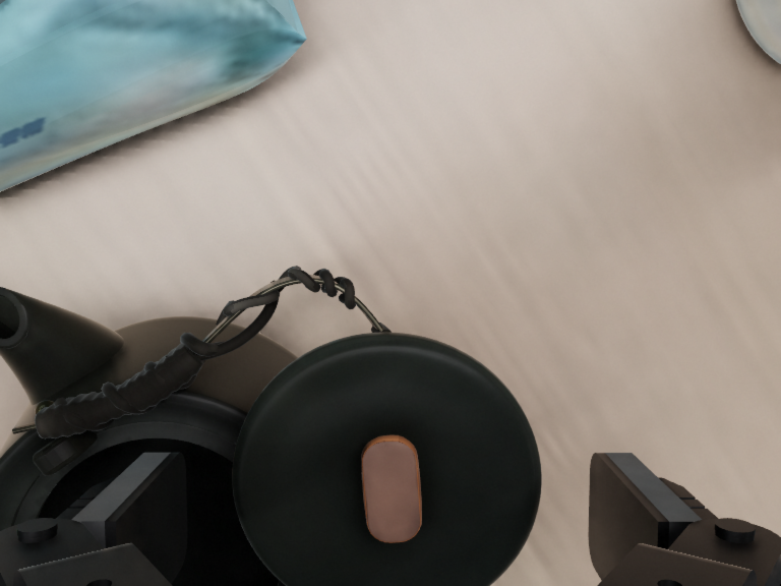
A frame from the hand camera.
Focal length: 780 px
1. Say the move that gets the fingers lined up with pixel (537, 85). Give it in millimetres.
44 millimeters to the right and 93 millimeters up.
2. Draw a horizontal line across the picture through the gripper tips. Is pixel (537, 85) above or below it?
Above.
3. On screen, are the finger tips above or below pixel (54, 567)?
Above.
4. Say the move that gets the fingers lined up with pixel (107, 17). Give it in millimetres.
59 millimeters to the left and 96 millimeters up.
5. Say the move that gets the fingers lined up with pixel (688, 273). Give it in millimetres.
92 millimeters to the right and 38 millimeters up.
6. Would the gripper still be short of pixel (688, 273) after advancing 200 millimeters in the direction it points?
No.
